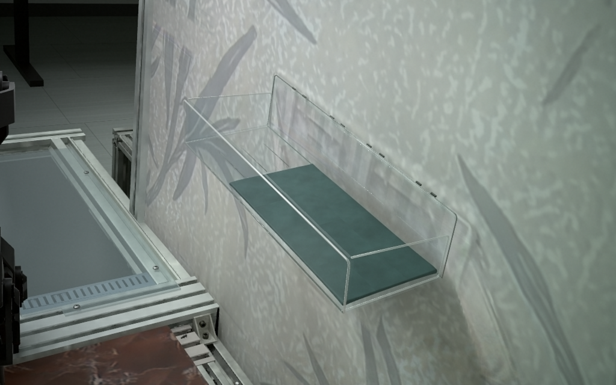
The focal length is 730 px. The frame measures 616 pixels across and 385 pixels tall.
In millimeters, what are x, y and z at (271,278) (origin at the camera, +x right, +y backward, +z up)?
(-49, -987, -116)

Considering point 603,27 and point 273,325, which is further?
point 273,325

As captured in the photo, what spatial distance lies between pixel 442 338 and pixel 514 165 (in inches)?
7.97

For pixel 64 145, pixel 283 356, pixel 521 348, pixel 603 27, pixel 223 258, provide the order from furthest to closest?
pixel 64 145
pixel 223 258
pixel 283 356
pixel 521 348
pixel 603 27

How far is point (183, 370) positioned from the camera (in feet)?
3.293

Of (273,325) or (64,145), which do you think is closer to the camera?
(273,325)

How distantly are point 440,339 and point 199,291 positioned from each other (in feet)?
1.776

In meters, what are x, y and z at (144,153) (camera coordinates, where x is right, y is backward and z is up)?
(-0.285, -1.276, 0.069)

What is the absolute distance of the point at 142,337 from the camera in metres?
1.052

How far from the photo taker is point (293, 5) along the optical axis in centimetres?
83.2

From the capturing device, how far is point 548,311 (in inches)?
23.57

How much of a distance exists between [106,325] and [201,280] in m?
0.178

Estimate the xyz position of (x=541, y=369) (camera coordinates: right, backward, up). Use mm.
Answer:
(196, -614, -148)

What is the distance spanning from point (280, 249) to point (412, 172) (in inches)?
11.59

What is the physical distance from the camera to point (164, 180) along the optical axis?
1.241 metres

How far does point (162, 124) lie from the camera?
1.211 m

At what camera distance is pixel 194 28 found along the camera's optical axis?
1056 mm

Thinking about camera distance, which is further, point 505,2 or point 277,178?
point 277,178

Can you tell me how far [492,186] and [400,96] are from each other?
0.137m

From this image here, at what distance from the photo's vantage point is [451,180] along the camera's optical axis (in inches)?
26.36

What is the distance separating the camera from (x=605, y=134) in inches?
20.84

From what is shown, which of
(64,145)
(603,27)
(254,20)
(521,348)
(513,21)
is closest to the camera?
(603,27)

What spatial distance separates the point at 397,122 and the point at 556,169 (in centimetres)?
18.9
